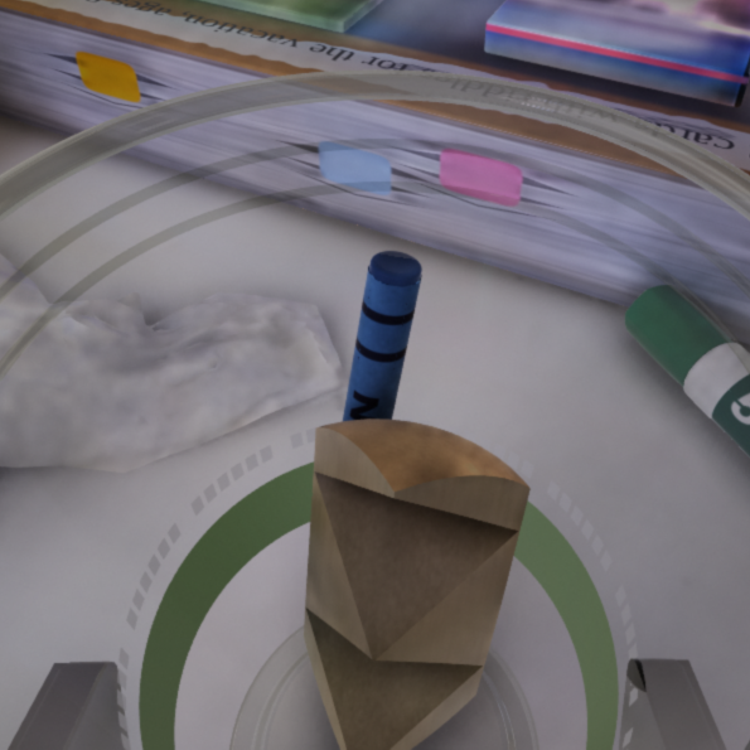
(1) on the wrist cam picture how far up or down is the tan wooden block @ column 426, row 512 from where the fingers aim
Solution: up: 1.9 cm
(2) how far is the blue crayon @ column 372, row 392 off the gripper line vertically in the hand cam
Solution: up: 3.6 cm
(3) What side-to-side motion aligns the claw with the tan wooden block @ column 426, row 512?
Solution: right: 0.7 cm
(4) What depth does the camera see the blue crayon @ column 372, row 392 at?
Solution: 12.3 cm
